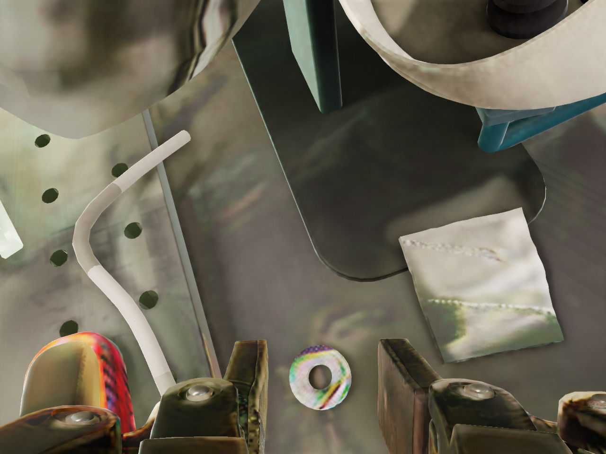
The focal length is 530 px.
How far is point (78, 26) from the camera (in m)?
0.060
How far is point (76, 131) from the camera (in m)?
0.073
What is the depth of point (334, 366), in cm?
15.9
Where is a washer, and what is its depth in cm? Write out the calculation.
Pixel: (342, 373)
Opposite edges: (320, 345), (320, 410)
Span in pixels = 410 - 345 = 65 px
Actual span ~ 1.9 cm
Depth = focal length * actual span / span in pixels = 530 * 1.9 / 65 = 15.5 cm
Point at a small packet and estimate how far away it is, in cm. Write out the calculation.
Pixel: (460, 300)
Opposite edges: (462, 220), (499, 353)
Span in pixels = sqrt((499 - 462)**2 + (353 - 220)**2) = 138 px
Actual span ~ 4.3 cm
Depth = focal length * actual span / span in pixels = 530 * 4.3 / 138 = 16.5 cm
